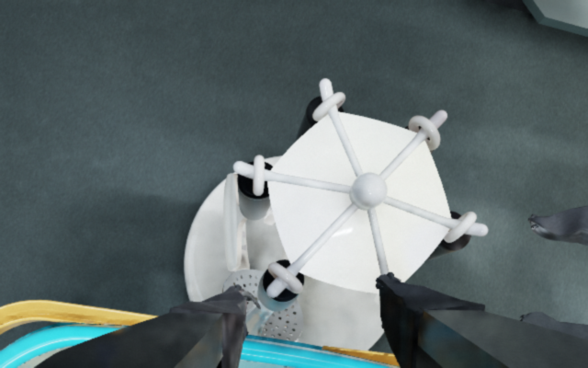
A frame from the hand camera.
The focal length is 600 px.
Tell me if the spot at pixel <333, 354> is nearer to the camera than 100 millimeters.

No

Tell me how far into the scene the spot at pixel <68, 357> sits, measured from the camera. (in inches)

3.6 inches

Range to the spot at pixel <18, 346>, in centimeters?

23.7 centimeters

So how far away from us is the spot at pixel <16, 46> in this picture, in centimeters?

40.0 centimeters

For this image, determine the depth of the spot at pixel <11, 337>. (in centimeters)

35.7 centimeters

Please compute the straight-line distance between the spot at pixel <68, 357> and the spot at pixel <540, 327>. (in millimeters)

81 millimeters

